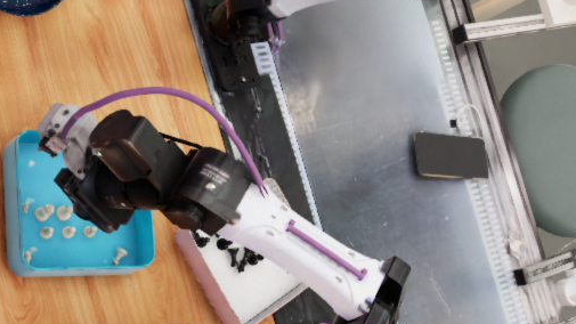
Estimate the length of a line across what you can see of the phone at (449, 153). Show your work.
Real span ≈ 8.2 cm
Opposite edges: (448, 178), (451, 134)
Span in the image = √((451 - 448)² + (178 - 134)²) = 44 px
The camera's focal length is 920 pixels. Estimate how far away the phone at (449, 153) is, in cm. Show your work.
Distance from the camera = focal length · real span / span in the image = 920 · 8.2 / 44 = 171.5 cm
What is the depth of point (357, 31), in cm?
158.6
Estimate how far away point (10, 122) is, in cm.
124.0
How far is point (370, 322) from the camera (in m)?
0.979
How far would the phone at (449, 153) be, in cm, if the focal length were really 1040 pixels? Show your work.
Distance from the camera = focal length · real span / span in the image = 1040 · 8.2 / 44 = 193.8 cm
